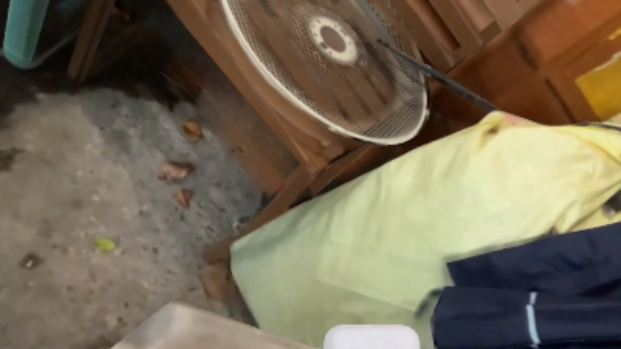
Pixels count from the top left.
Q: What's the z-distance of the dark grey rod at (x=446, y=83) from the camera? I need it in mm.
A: 790
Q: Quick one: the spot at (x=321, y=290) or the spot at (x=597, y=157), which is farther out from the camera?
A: spot at (x=321, y=290)
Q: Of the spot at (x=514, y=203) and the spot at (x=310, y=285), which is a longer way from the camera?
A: spot at (x=310, y=285)
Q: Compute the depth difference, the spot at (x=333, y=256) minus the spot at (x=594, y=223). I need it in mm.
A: 143
